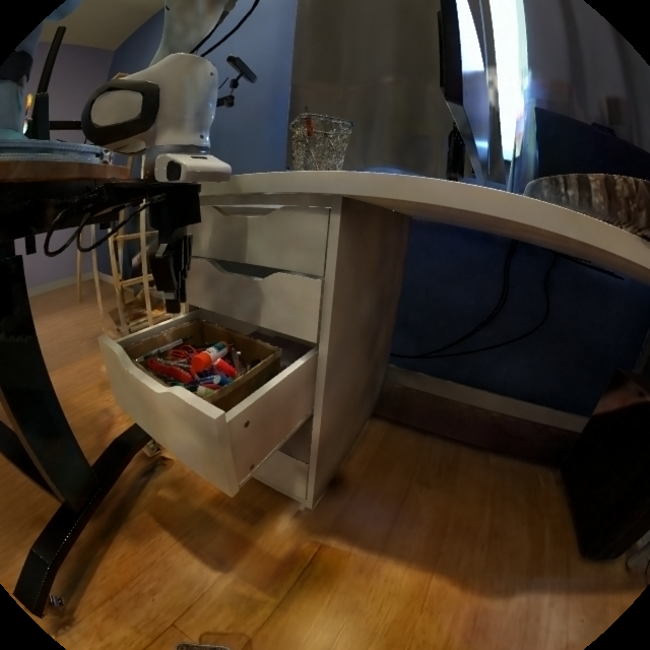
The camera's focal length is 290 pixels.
**How much distance lies between the black monitor located at [459, 66] and the furniture located at [141, 231], point to point?
1. 453 millimeters
2. 991 millimeters
3. 95 millimeters
4. 207 millimeters**
2.

**What is the distance between the camera and the grey mesh pen holder located at [296, 166]?
1. 139 millimeters
2. 305 millimeters
3. 206 millimeters
4. 452 millimeters**
4.

**Which of these is closer to the viewer: the spot at [216, 242] or the open drawer located at [263, 423]?
1. the spot at [216, 242]
2. the open drawer located at [263, 423]**
2.

**Next, the distance between the grey mesh pen holder located at [296, 166] and the open drawer located at [263, 423].
1. 1529 millimeters
2. 423 millimeters
3. 804 millimeters**
2.

**the spot at [633, 231] further than 100 millimeters from cam
1. Yes
2. No**
1.

